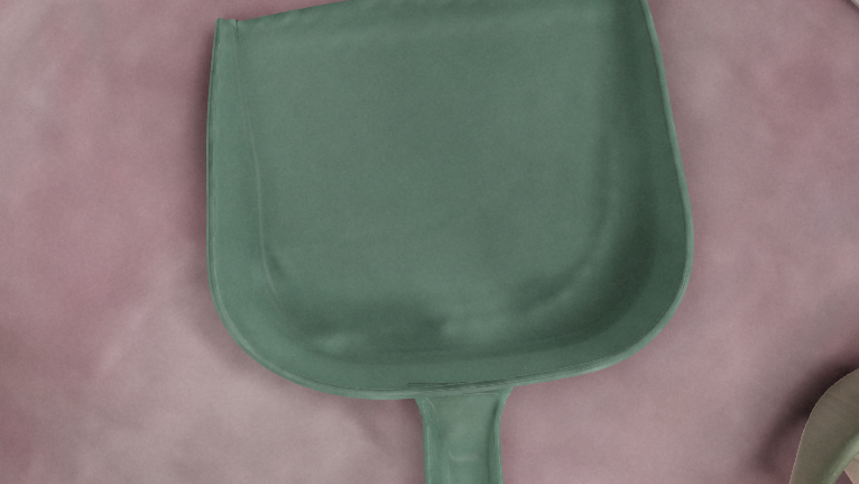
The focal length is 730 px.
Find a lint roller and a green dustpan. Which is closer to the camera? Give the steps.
Lint roller: at (851, 408), depth: about 19.6 cm
Green dustpan: at (405, 231), depth: about 22.7 cm
Compare the depths: 19.6 < 22.7
Closer to the camera: lint roller
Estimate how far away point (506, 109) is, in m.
0.224
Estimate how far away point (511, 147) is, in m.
0.224
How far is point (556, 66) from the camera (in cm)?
22.2
